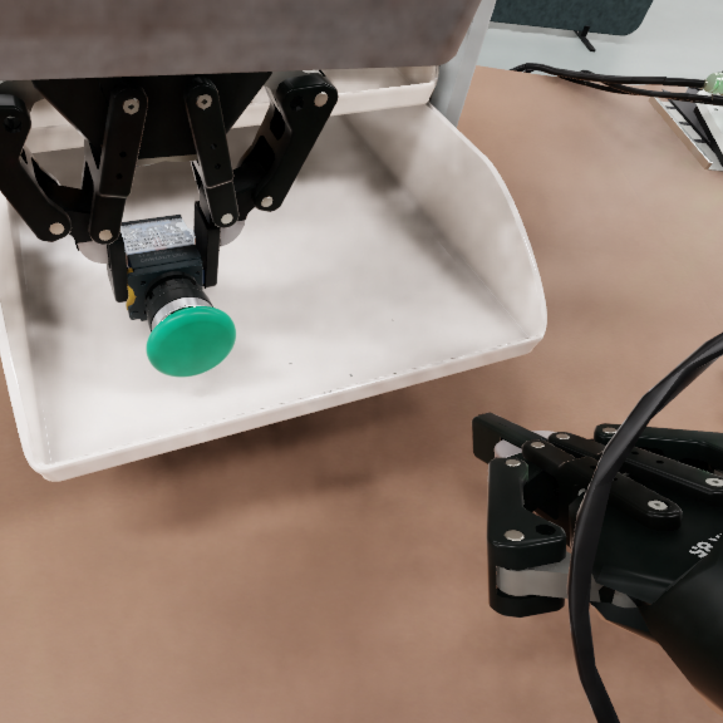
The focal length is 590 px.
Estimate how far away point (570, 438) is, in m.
0.236
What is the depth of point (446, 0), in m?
0.127
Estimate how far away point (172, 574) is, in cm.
30.3
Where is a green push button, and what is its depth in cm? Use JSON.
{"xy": [175, 313], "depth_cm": 23.8}
